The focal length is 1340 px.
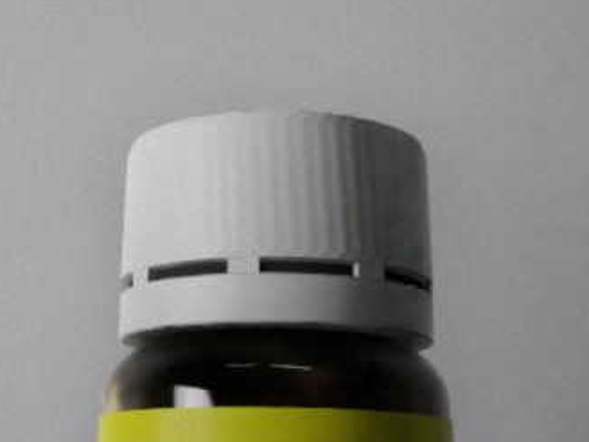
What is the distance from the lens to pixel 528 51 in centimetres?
14.1

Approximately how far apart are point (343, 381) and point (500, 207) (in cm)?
6.0

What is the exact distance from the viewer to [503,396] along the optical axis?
0.437 ft

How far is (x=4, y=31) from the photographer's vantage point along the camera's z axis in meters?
0.140

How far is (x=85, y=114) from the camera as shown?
0.455 feet

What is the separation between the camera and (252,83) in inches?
5.50

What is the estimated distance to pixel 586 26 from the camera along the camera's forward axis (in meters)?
0.142

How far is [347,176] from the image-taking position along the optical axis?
8.5 cm

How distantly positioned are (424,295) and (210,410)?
0.056ft

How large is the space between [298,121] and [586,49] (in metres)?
0.065

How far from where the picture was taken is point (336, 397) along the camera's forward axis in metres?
0.080

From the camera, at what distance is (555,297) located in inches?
5.34

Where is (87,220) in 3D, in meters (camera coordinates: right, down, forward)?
(-0.021, 0.000, 0.136)

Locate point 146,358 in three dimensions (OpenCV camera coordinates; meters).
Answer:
(-0.009, 0.009, 0.085)

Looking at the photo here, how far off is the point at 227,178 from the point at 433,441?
21 millimetres

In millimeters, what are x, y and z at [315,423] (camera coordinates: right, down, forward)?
(1, 12, 80)

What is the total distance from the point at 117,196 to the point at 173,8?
2.1cm
